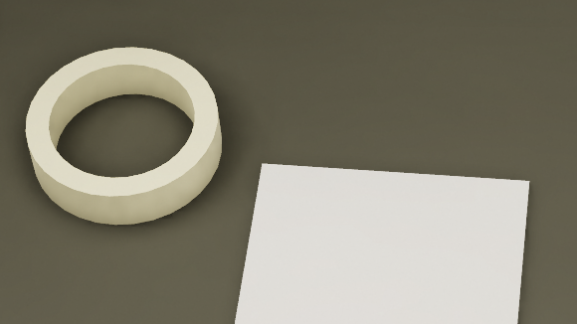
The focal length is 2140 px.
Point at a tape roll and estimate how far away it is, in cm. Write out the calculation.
Position in the image: (63, 99)
Opposite edges: (30, 154), (218, 117)
Size in pixels = √((218 − 30)² + (154 − 117)²) = 192 px
Physical size ≈ 9.8 cm
Depth = focal length × physical size / size in pixels = 2140 × 9.8 / 192 = 109.2 cm
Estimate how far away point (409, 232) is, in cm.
109.5
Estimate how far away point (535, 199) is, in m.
1.108
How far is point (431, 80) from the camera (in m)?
1.154
